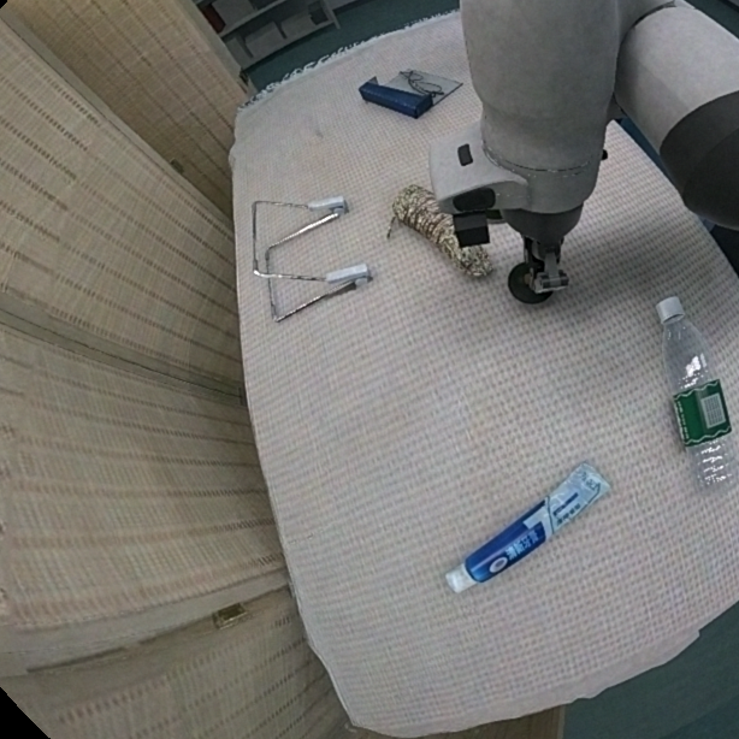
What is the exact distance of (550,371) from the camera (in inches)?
15.37

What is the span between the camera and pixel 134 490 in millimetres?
395

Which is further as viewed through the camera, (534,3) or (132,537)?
(132,537)

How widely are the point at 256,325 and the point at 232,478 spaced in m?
0.273

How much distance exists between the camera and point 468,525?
15.13 inches

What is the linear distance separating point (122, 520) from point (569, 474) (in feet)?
1.723

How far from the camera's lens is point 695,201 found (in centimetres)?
11.4

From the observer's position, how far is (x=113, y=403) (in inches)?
18.36

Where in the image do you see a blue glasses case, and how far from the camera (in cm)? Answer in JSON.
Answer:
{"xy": [396, 99], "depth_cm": 54.8}

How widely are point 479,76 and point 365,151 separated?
1.652ft

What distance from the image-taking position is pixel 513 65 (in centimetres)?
11.9

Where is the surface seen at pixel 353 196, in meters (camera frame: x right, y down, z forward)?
(-0.032, -0.285, 0.559)

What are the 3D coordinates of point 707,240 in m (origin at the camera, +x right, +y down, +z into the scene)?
(0.472, -0.177, 0.330)

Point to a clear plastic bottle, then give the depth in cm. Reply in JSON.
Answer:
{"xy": [717, 457], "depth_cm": 24.3}

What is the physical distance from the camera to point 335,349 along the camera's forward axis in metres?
0.500

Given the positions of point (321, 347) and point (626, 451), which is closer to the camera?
point (626, 451)

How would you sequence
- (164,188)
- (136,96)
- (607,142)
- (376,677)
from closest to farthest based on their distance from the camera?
(376,677), (607,142), (164,188), (136,96)

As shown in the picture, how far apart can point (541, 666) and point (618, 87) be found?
1.839 feet

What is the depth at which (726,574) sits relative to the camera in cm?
23.9
